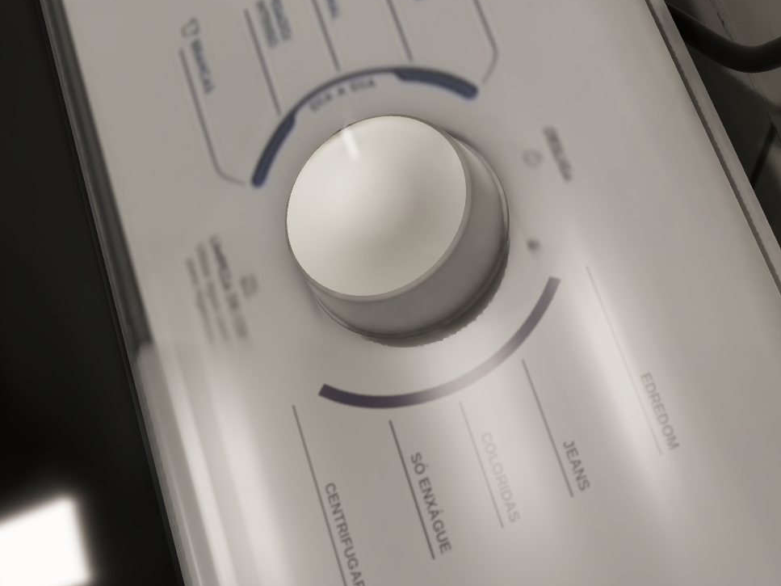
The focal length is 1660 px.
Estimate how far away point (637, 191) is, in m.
0.443
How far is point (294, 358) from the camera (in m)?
0.452
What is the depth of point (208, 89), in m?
0.495
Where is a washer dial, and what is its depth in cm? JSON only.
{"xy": [390, 250], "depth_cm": 43.3}
